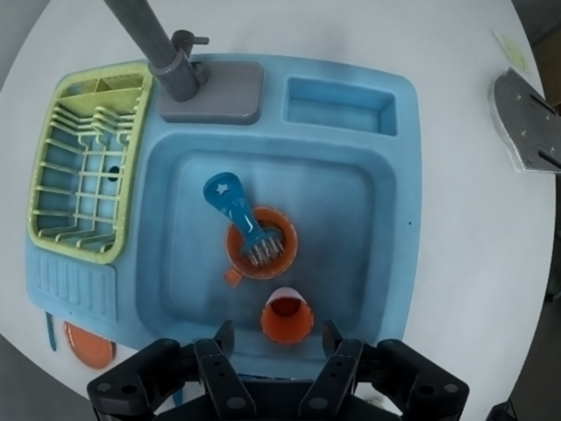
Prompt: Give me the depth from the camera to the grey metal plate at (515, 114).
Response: 26.9 cm

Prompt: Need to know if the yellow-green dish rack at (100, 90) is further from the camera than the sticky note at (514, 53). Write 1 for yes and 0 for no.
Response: 0

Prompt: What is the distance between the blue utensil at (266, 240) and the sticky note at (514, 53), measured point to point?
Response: 60.2 cm

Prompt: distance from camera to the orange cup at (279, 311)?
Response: 23.5 cm

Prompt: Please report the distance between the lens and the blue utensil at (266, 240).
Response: 21.3 cm

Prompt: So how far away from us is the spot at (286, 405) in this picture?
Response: 7.1 cm

